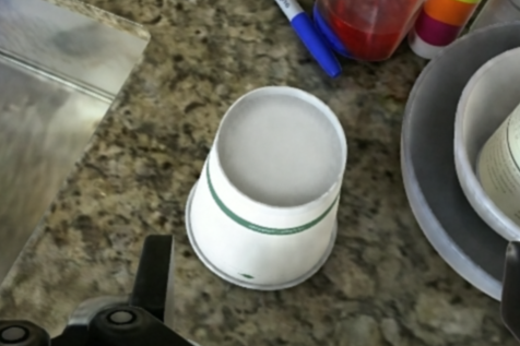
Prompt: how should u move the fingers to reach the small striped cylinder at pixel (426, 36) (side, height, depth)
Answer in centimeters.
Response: Right 11.5 centimetres, then up 3.0 centimetres, then forward 26.7 centimetres.

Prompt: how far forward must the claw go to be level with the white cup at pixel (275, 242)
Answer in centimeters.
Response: 13.4 centimetres.

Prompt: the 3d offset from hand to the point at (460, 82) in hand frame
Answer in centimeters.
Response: Right 12.6 centimetres, then up 0.6 centimetres, then forward 23.2 centimetres.

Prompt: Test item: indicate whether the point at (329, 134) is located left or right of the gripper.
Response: Right.

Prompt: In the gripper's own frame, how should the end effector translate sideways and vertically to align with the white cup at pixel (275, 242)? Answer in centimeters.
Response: Right 0.3 centimetres, then down 5.9 centimetres.

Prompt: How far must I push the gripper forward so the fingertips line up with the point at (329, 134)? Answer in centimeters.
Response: 13.4 centimetres.

